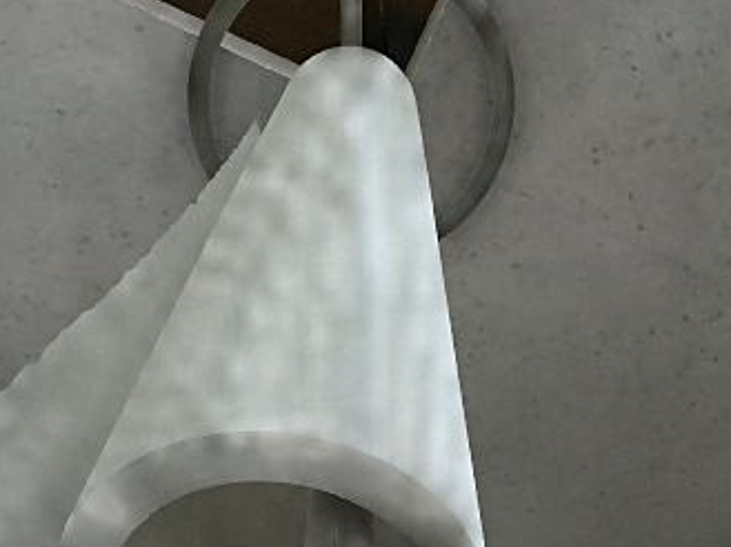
The point at (92,23) from the point at (176,18), distance, in cm? Tell me briefly. Answer: About 3.8 centimetres, straight-line.
The point at (403,532) from the point at (176,541), distance, in cm? Tell me briefly. Answer: About 5.0 centimetres, straight-line.
The point at (58,7) from the point at (5,325), distance, in cm? Tell me briefly. Answer: About 16.7 centimetres, straight-line.
